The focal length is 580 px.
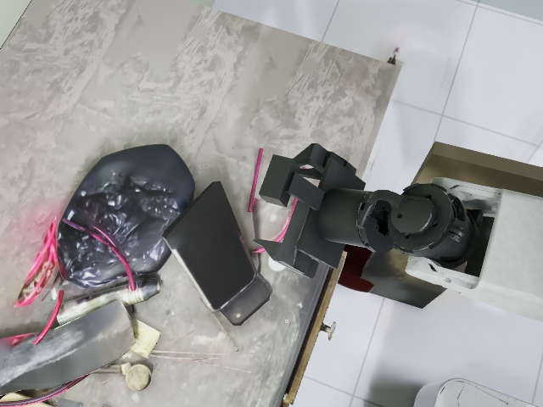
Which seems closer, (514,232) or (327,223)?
(514,232)

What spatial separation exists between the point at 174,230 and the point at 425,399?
32.02 inches

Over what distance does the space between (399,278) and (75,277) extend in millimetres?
755

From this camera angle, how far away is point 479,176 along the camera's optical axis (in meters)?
0.749

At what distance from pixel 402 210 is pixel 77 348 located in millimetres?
455

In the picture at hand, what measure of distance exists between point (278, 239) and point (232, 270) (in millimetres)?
88

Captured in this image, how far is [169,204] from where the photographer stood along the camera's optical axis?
0.797 metres

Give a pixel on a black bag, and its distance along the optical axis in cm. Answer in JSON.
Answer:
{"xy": [136, 192], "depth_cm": 79.7}

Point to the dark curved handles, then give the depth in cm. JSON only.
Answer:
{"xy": [41, 399], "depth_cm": 70.1}

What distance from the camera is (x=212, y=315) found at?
2.553 ft

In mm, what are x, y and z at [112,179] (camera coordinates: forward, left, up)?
(802, 220, 33)

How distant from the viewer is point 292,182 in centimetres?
54.8

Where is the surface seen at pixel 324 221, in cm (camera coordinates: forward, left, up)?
(59.2, -5.4, -1.9)

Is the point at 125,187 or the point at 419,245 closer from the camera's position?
the point at 419,245

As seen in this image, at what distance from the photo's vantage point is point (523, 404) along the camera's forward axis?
1.164m

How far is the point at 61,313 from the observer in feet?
2.487

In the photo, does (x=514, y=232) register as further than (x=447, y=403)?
No

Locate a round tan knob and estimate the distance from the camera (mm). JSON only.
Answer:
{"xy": [133, 381], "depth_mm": 731}

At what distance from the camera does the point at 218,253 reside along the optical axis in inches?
29.12

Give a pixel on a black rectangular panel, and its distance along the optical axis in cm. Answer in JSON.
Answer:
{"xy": [207, 234], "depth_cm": 72.4}

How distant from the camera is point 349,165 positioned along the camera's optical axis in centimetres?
65.5
